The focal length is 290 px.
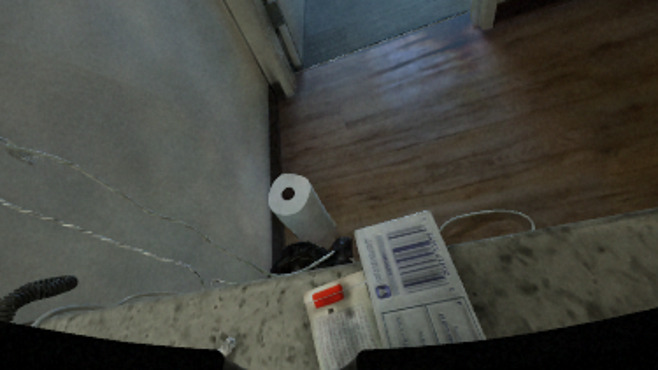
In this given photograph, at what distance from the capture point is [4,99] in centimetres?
33.0

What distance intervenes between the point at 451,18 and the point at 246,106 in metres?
1.12

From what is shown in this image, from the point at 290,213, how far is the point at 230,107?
0.46 metres

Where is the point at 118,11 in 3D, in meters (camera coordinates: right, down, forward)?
(-0.425, -0.346, 0.570)

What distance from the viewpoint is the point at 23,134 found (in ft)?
1.12

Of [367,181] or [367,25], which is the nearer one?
[367,181]

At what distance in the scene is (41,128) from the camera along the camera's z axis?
36.3 cm

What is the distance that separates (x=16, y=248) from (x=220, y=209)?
457 millimetres

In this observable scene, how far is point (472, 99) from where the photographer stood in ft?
4.14

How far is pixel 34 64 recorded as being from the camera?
1.237 feet

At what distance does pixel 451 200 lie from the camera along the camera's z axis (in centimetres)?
105.9

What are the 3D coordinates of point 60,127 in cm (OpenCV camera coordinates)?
(-38.4, -8.2, 38.9)

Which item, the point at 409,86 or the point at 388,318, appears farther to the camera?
the point at 409,86

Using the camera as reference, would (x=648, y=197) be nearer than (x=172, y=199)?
No

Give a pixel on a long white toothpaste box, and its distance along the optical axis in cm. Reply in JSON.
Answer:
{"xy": [402, 267], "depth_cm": 11.9}

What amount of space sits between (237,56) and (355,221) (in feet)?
2.65

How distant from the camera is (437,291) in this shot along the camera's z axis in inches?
4.38

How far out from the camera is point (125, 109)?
519mm
